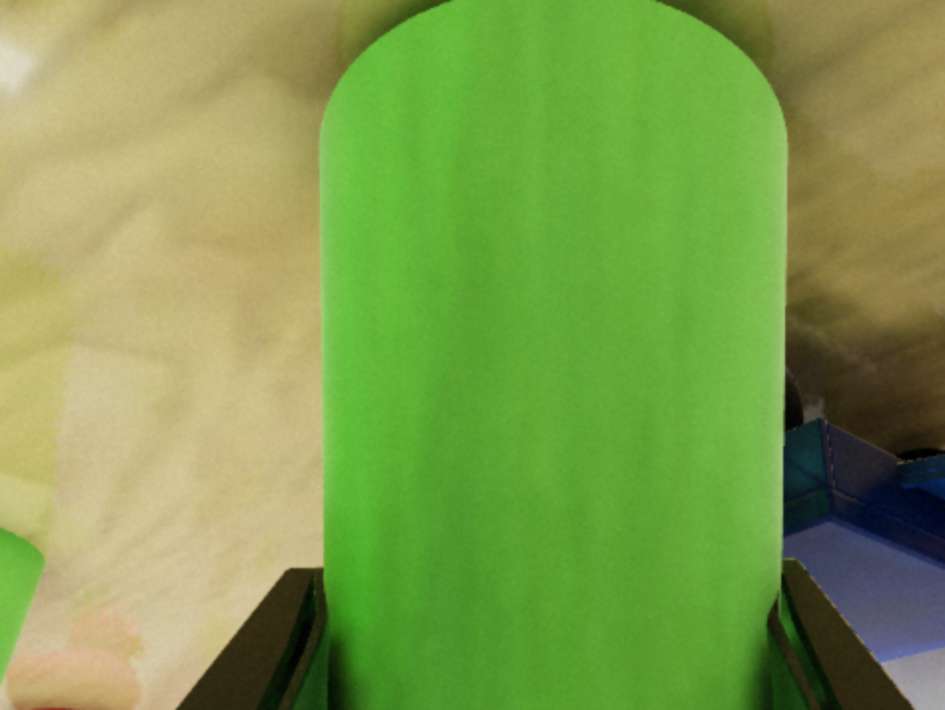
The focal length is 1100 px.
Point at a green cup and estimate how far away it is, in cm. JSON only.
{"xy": [528, 543], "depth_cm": 9.5}
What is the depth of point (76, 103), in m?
0.148
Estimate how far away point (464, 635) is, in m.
0.093
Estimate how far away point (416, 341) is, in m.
0.107
